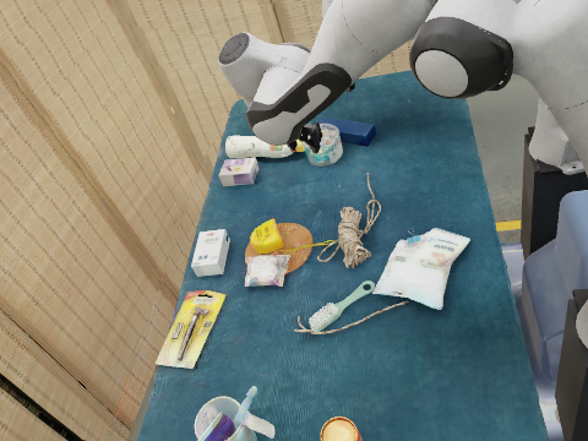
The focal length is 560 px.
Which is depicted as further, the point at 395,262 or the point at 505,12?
the point at 395,262

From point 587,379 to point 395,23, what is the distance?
68.6 cm

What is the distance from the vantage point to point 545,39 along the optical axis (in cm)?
60.0

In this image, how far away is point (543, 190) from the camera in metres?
1.295

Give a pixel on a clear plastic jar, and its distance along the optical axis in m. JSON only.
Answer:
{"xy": [327, 161], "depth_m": 1.443}

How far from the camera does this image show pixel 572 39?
1.933 feet

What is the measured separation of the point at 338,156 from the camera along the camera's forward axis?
145.2cm

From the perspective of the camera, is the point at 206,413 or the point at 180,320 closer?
the point at 206,413

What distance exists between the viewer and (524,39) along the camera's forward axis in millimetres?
616

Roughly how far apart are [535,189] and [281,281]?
638mm

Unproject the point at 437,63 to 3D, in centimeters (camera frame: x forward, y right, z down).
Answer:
(62.9, 16.3, -17.9)

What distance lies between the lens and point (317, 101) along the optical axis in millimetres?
852

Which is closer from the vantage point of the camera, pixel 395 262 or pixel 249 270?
pixel 395 262

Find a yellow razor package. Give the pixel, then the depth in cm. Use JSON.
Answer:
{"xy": [183, 349], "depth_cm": 113.3}

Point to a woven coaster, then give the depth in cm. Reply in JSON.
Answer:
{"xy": [294, 239], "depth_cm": 129.2}

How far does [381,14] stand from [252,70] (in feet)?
1.113

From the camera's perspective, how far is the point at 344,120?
4.976 ft

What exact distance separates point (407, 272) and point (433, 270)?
0.050 meters

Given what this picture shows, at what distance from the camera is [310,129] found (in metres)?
1.160

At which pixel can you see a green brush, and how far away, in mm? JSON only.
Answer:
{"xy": [316, 322], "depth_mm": 1105}

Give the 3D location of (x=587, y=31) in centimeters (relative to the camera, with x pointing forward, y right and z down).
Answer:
(58.6, 31.4, -20.3)

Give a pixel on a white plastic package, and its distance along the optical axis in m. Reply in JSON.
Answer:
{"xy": [402, 277], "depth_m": 1.095}
